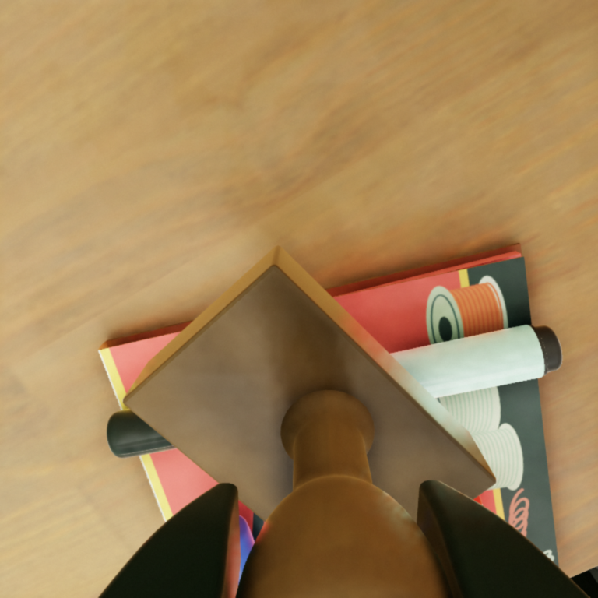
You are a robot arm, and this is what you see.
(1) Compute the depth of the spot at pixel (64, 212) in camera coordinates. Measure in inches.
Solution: Approx. 6.3 in.
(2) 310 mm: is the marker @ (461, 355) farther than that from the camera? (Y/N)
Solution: N.
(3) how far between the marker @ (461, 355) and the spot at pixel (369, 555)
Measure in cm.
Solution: Approx. 9.8 cm.
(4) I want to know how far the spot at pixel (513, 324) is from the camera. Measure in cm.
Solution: Approx. 15.5 cm.
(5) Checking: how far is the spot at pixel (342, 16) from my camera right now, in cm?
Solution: Approx. 14.5 cm.
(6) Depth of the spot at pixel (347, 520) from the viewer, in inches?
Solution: Approx. 2.4 in.
